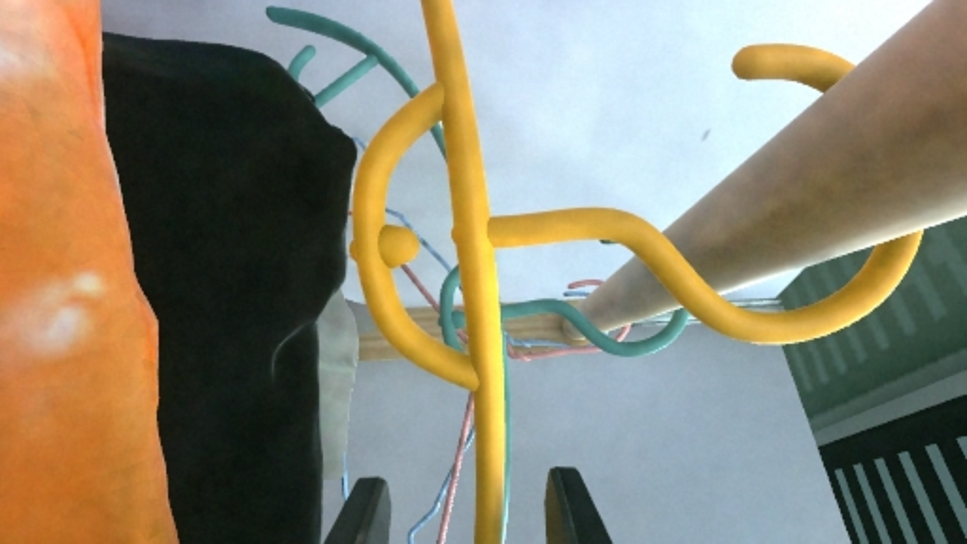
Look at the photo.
Give the two-axis move, ignoring depth, that centers the gripper on the yellow hanger at 446,101. Give it in cm. Positive means right and up. Answer: [-0.5, 9.0]
What's the planar correction from the current tool axis to the spot at 867,271? Give it in cm. Use signs: + is right and up. Answer: [8.0, 5.7]
Determine if the end effector, advanced 5 cm along its pointing direction, would still be short of the spot at 218,150. Answer: yes
To grab the spot at 297,459, do I steer left or right? Answer: left
Determine the vertical component, in the gripper camera image, of the spot at 218,150's offset from the gripper's pointing line. Give it in cm. Count up as positive. Answer: 6.9
Please say if the spot at 218,150 is on the left or right of the tool. Answer: left
Determine if the end effector, advanced 10 cm along its pointing direction, would still be short of the spot at 297,459. Answer: no
How far forward must the end effector still travel before its fingertips draw level with the yellow hanger at 446,101? Give it in cm. Answer: 1.6
